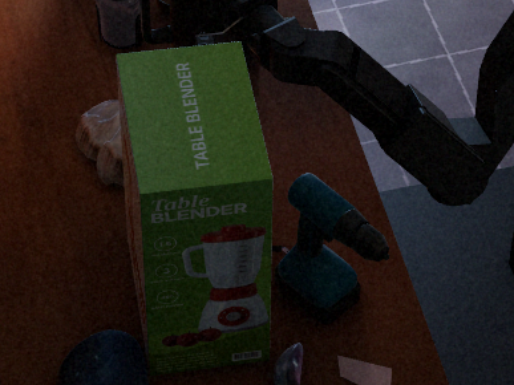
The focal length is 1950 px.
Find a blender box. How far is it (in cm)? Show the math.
Location: (203, 296)
Endpoints: (186, 46), (213, 367)
Span in the image = sqrt((213 - 186)**2 + (367 - 46)**2) = 322 px
True span ~ 44.5 cm
Depth = focal length * true span / span in the image = 1950 * 44.5 / 322 = 269.5 cm
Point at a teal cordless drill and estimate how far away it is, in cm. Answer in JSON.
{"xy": [336, 283], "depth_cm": 267.8}
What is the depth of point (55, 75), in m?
2.998
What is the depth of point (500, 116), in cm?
280.5
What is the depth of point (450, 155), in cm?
278.5
